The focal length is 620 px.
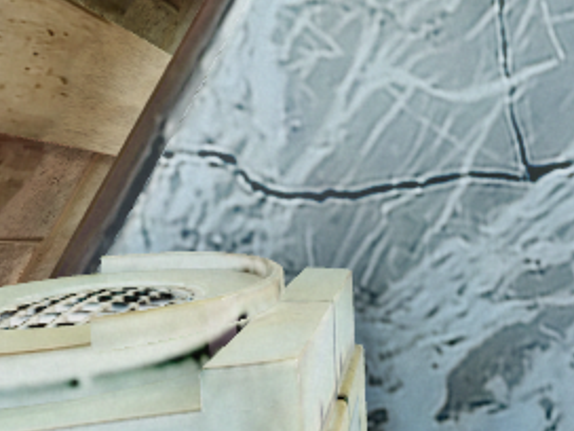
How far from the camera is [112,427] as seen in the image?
0.093 meters

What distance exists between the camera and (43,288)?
16.0 centimetres

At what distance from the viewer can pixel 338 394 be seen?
0.441 feet

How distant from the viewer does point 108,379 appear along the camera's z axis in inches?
4.17

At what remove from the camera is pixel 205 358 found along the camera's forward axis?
113 millimetres

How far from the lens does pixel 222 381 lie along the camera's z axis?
3.67 inches

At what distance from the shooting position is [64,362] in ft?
0.342
